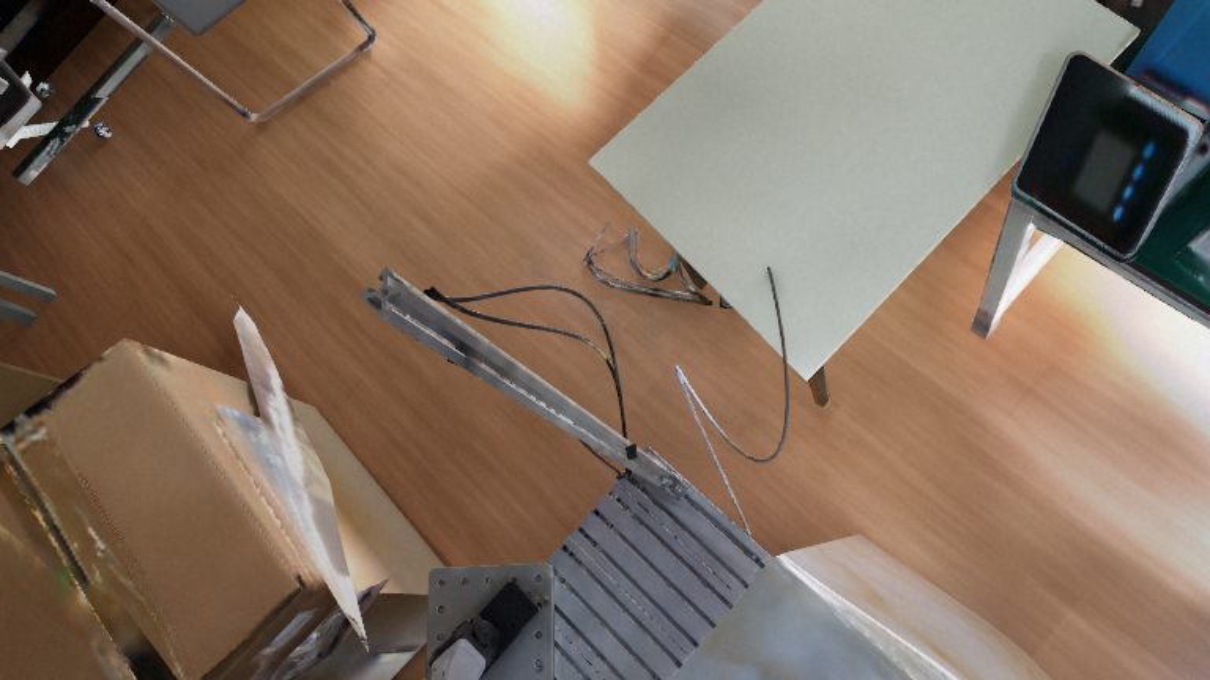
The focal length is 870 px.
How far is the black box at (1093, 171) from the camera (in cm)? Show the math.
Actual size ≈ 26.6 cm
Edge pixels: (1064, 228), (1139, 85)
Size in pixels = sqrt((1139 - 1064)^2 + (228 - 85)^2) = 161 px
Distance from the camera = focal length * actual size / size in pixels = 870 * 26.6 / 161 = 143.7 cm
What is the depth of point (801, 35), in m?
1.628
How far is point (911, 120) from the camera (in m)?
1.517
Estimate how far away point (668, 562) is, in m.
1.401
